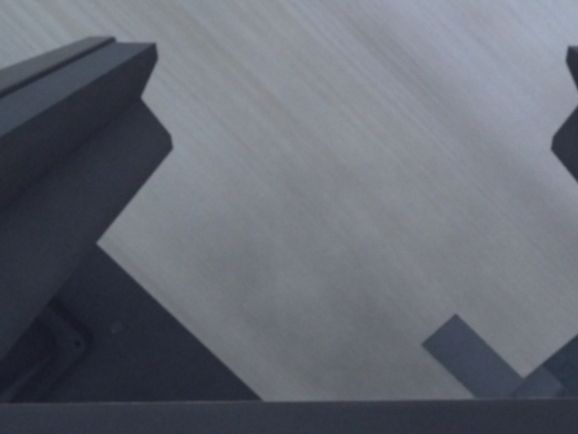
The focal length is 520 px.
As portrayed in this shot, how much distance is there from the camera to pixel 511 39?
0.573 ft

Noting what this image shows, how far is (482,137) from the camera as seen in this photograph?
0.19m

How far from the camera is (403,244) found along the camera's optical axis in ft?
0.68

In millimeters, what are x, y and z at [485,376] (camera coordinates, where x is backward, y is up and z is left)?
(-213, -65, -83)

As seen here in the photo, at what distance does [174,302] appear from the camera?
0.24 metres

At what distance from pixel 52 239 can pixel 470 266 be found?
0.551ft

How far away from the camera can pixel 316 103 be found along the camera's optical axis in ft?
0.66

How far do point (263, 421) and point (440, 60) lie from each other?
0.602ft

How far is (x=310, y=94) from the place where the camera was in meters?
0.20

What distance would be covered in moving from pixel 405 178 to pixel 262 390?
11.5 centimetres

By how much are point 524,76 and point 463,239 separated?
6.8cm

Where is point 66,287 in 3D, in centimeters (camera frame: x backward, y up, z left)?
(-52.7, -5.9, 19.5)

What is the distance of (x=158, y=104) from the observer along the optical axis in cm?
21.9

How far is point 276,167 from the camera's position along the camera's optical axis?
213mm

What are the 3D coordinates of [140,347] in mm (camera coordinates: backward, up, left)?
(-525, -115, 129)

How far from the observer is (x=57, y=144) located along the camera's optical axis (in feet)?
0.23
